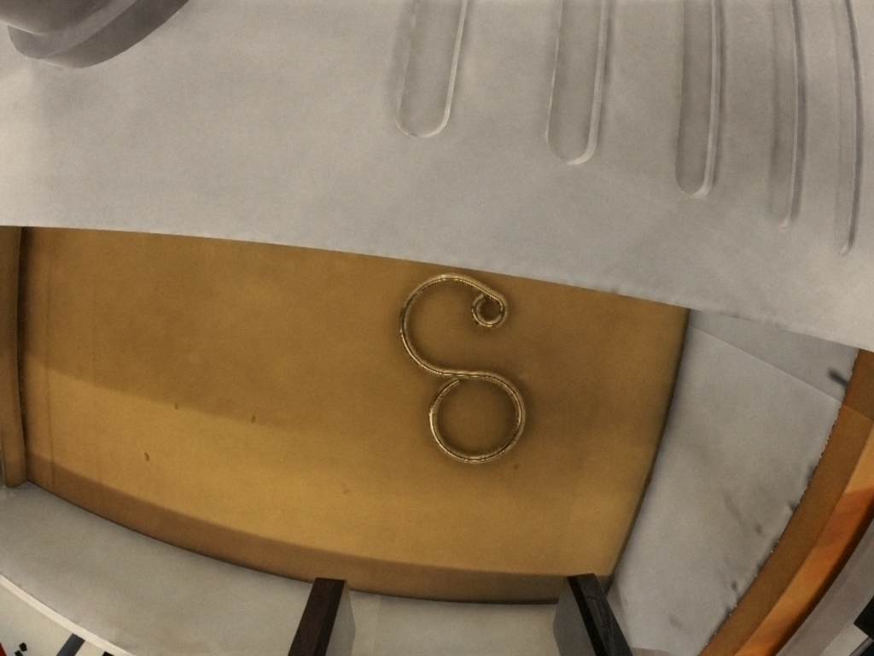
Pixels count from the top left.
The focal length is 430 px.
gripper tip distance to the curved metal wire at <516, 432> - 7 cm
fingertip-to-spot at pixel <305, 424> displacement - Left: 5 cm, up: 2 cm and forward: 7 cm
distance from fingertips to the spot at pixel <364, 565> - 9 cm
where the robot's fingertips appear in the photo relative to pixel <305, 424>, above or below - Below
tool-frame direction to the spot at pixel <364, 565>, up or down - Down
